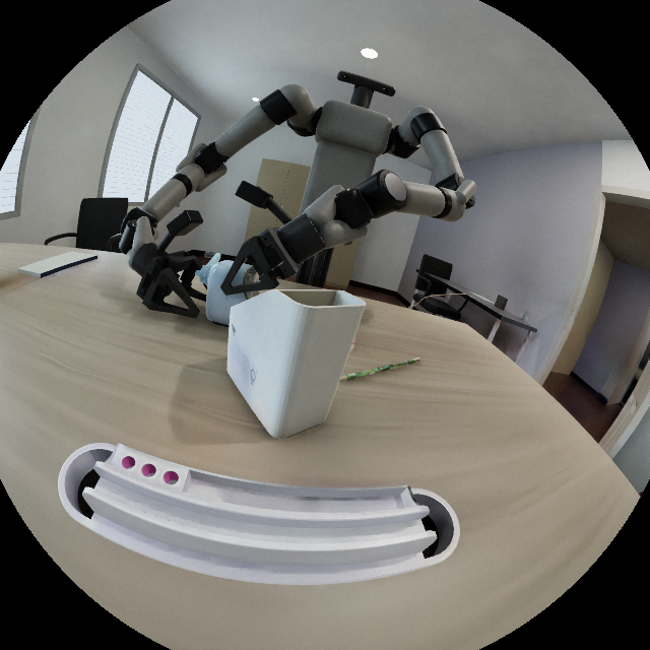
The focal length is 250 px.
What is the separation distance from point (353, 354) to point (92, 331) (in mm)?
376

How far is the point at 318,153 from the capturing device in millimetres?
555

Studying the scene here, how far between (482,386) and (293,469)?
357 millimetres

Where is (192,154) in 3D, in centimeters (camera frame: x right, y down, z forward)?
(-32.9, -42.2, 45.1)

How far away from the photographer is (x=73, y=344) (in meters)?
0.189

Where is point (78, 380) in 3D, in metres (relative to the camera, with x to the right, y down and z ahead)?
(-0.244, 0.055, 0.154)

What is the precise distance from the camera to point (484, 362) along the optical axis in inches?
18.54

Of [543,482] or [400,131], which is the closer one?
[543,482]

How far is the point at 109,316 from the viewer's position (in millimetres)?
268

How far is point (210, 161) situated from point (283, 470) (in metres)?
0.650

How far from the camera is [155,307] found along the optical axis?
0.970 feet

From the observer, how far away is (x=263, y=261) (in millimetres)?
277

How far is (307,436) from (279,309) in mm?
116

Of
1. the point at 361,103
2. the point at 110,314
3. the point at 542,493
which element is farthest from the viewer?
the point at 361,103

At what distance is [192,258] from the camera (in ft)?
1.175

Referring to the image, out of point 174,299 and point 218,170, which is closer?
point 174,299

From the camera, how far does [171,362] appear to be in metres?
0.235
